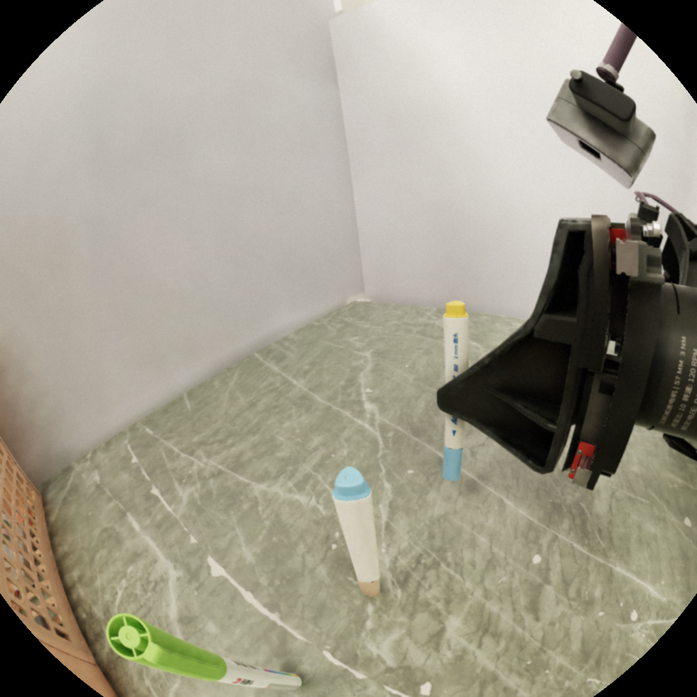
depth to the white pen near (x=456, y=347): 15 centimeters
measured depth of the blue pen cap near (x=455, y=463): 17 centimeters
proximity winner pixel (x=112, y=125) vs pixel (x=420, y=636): Pixel (x=420, y=636)
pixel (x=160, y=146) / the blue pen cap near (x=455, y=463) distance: 52 centimeters
